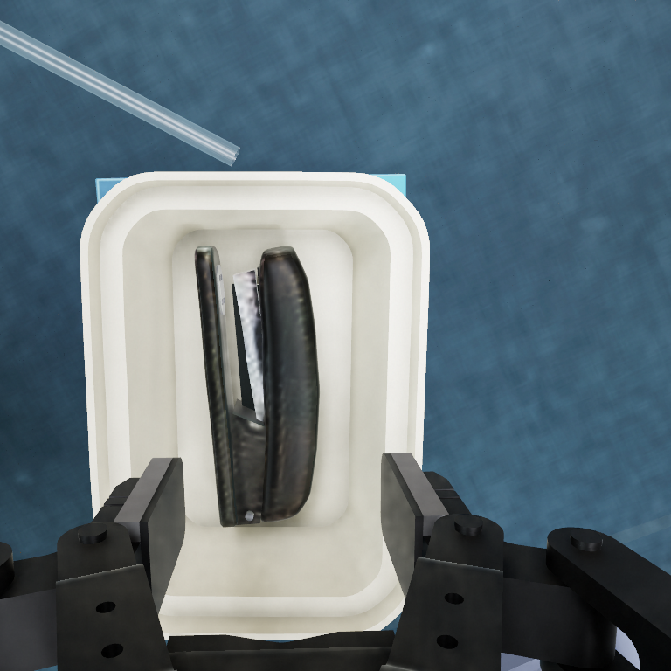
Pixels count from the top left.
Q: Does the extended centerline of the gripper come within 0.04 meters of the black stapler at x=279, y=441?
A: Yes.
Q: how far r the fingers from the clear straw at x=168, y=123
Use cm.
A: About 21.8 centimeters.
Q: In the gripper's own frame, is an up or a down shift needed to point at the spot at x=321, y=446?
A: Down.
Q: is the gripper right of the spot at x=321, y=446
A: No.
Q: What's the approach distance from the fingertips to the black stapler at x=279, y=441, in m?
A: About 0.103 meters.
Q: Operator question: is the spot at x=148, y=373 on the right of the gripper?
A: No.
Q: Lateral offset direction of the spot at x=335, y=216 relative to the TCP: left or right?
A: Right.
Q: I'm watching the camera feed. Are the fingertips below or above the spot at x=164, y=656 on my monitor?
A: Above.
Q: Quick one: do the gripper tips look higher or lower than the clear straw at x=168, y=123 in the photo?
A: Lower.
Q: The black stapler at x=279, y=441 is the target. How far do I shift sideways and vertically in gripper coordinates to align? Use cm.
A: Left 0.1 centimeters and down 2.2 centimeters.
